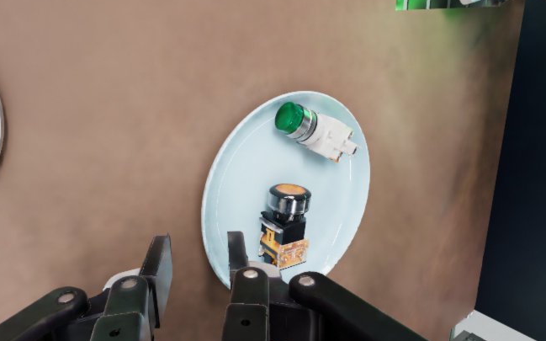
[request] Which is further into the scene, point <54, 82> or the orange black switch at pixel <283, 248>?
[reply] I think the orange black switch at pixel <283, 248>.
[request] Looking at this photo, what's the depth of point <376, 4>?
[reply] The depth is 336 mm.
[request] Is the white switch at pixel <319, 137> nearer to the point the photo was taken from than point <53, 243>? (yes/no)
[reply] no
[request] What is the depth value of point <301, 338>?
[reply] Its depth is about 113 mm.
